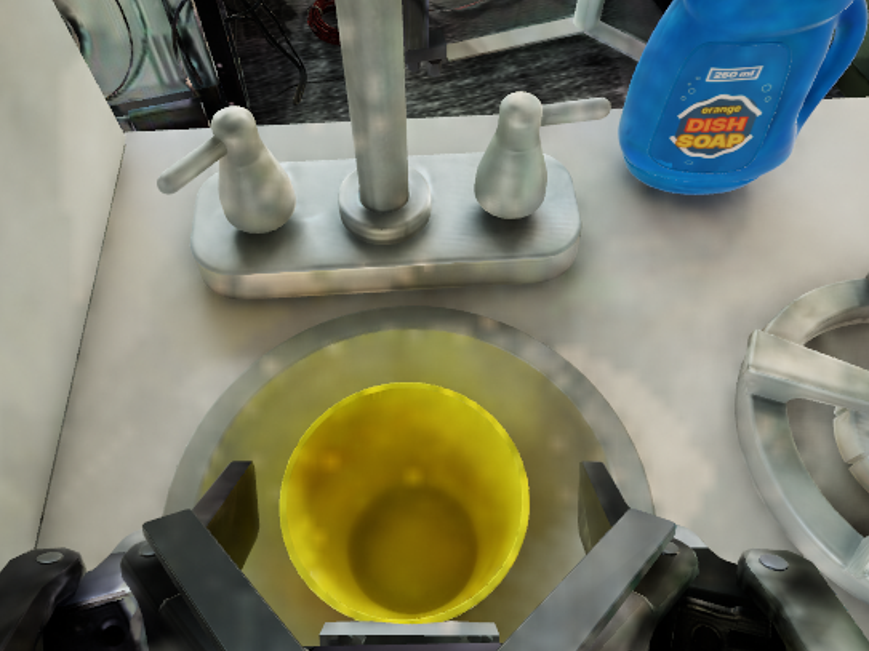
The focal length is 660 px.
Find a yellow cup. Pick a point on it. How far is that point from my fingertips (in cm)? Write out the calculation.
Where the fingertips would meet: at (417, 472), depth: about 18.8 cm
Yellow cup: at (383, 458), depth: about 26.0 cm
Forward = object depth - fingertip depth = 26.0 - 18.8 = 7.2 cm
Right of the fingertips: about -1.5 cm
Down from the fingertips: about 0.7 cm
Distance = sqrt(forward^2 + right^2 + down^2) = sqrt(7.2^2 + (-1.5)^2 + 0.7^2) = 7.4 cm
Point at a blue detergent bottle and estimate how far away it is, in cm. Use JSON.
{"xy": [692, 128], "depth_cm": 25.5}
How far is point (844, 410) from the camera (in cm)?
23.7
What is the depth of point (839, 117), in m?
0.316
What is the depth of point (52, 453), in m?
0.233
